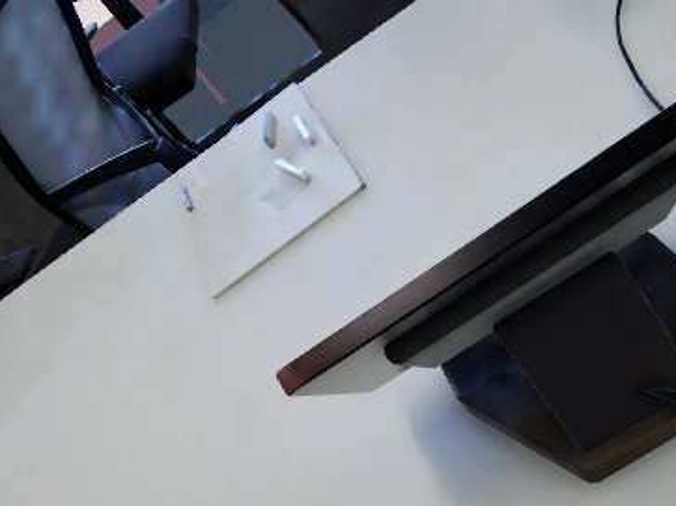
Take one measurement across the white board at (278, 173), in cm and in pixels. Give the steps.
Physical size ≈ 19.2 cm
Opposite edges: (196, 235), (330, 134)
Size in pixels = √((330 - 196)² + (235 - 134)²) = 168 px
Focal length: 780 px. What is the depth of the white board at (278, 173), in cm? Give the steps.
Distance = focal length × physical size / size in pixels = 780 × 19.2 / 168 = 89.1 cm
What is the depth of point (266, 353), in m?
0.70
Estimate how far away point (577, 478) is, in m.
0.45
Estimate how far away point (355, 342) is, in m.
0.35
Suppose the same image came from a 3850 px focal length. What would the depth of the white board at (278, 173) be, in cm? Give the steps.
Distance = focal length × physical size / size in pixels = 3850 × 19.2 / 168 = 440.0 cm
